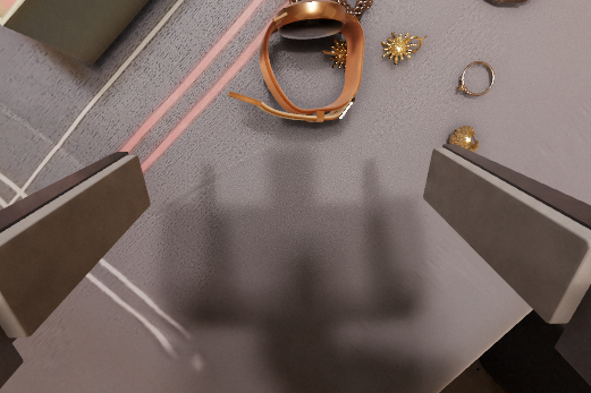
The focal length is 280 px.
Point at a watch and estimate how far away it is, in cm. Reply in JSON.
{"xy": [302, 14], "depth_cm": 12.8}
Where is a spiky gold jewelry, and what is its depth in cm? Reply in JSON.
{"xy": [399, 48], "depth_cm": 15.9}
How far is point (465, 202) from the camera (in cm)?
6.9
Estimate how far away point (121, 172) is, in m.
0.075
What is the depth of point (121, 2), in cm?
14.5
